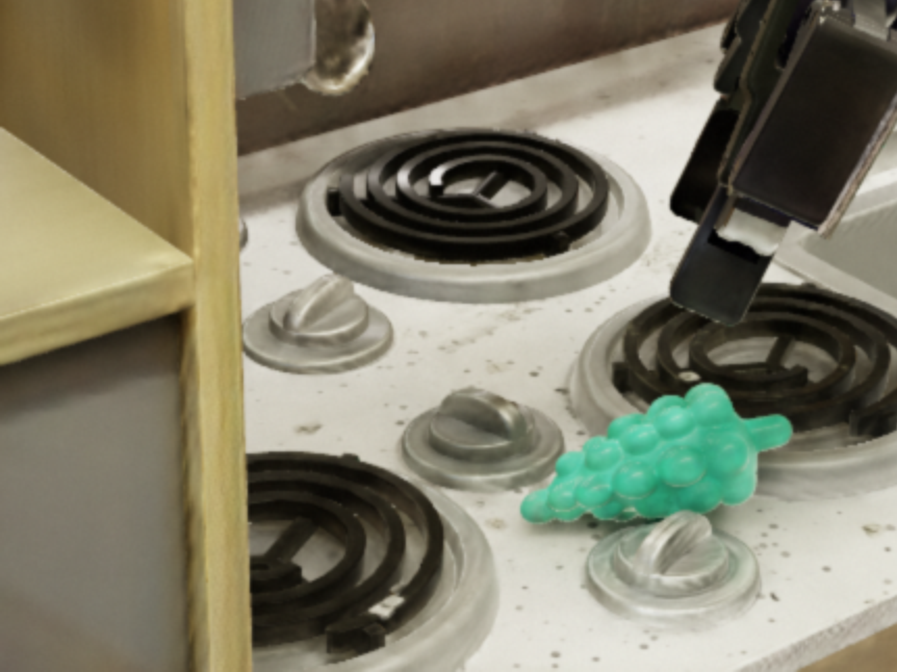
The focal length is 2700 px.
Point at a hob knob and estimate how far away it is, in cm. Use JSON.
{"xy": [490, 431], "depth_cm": 87.2}
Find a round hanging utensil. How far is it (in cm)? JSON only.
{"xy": [336, 71], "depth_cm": 101.6}
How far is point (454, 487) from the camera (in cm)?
86.1
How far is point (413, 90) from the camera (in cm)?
112.9
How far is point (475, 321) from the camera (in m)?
0.965
